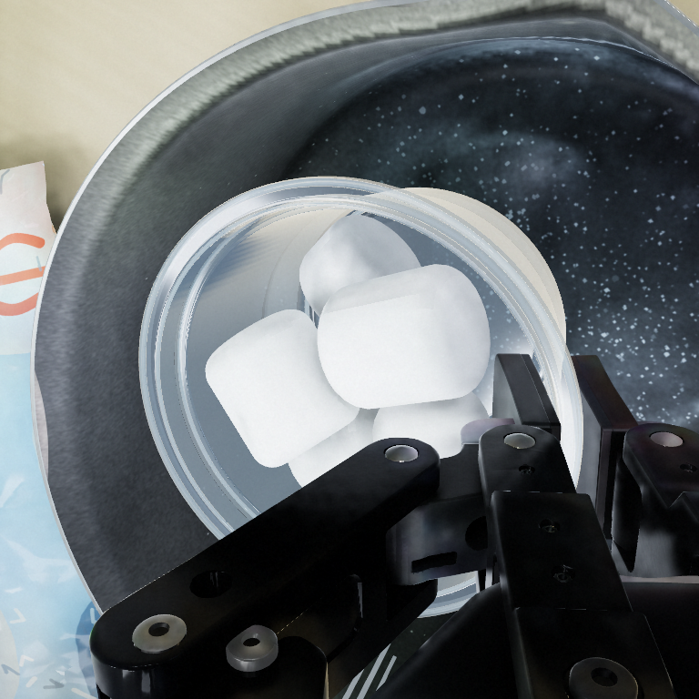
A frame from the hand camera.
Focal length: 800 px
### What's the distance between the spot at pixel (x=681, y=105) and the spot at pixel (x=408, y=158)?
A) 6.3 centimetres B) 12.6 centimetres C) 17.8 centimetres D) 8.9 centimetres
A)

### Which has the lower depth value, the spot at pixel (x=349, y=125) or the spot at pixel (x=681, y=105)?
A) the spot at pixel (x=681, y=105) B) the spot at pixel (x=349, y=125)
A)

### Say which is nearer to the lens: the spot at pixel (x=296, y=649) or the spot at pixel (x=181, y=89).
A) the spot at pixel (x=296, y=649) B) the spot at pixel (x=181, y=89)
A)

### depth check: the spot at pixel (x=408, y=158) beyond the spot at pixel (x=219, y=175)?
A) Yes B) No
A)

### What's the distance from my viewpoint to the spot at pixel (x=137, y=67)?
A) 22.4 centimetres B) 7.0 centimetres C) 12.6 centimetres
A)

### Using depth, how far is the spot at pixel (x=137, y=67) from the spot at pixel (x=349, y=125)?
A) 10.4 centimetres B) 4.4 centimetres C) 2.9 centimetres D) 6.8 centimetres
D)

